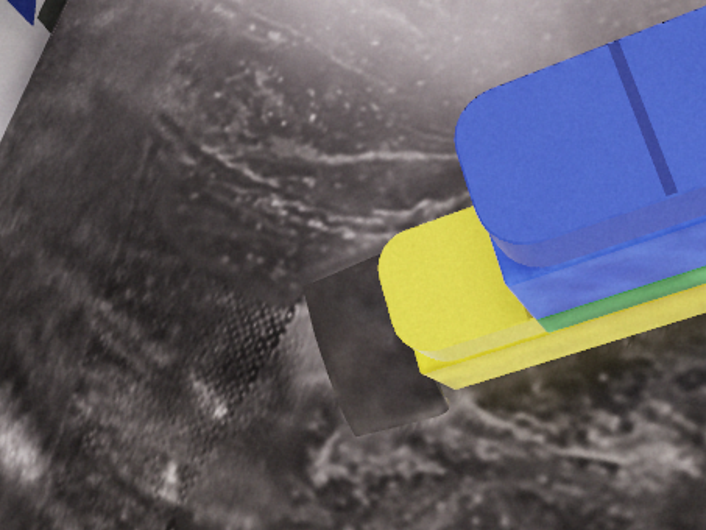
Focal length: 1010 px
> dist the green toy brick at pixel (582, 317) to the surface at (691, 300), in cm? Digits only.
3.2
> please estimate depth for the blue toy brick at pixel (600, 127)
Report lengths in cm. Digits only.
16.9
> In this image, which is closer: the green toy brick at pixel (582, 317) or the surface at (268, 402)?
green toy brick at pixel (582, 317)
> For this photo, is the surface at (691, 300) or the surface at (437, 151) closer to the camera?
surface at (691, 300)
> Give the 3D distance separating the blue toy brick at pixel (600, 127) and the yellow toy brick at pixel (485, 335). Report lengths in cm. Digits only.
7.1
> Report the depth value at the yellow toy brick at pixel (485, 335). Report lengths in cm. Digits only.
22.7
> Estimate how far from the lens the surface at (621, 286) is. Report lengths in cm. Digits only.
21.1
